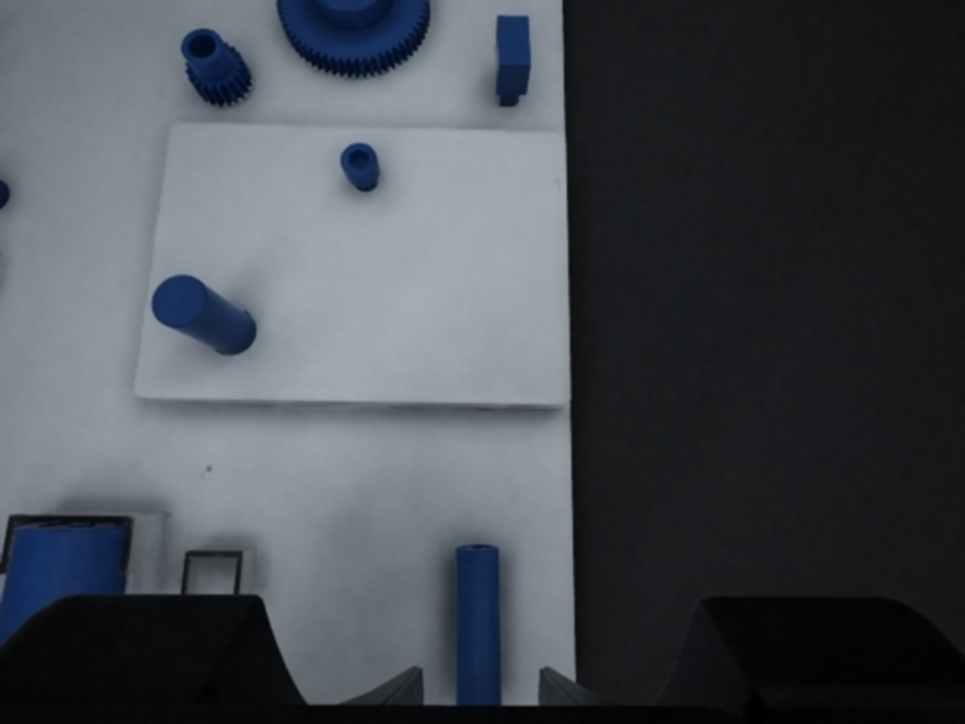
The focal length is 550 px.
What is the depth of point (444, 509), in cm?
19.4
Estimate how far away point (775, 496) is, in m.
0.204
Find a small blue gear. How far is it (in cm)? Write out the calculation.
Position in the image: (213, 74)
Opposite edges: (191, 83), (237, 51)
Apparent size = √((237 - 191)² + (83 - 51)²) = 56 px
True size ≈ 2.2 cm
Distance from the camera = focal length × true size / apparent size = 550 × 2.2 / 56 = 21.6 cm
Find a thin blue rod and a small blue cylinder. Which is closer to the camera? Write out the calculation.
Thin blue rod: at (471, 661), depth ≈ 17.1 cm
Small blue cylinder: at (356, 163), depth ≈ 19.4 cm
Depths: 17.1 < 19.4
Closer: thin blue rod
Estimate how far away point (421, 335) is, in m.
0.192
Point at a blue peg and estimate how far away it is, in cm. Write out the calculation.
Position in the image: (169, 303)
Opposite edges: (193, 339), (216, 292)
Apparent size = √((216 - 193)² + (339 - 292)²) = 52 px
True size ≈ 1.6 cm
Distance from the camera = focal length × true size / apparent size = 550 × 1.6 / 52 = 16.9 cm
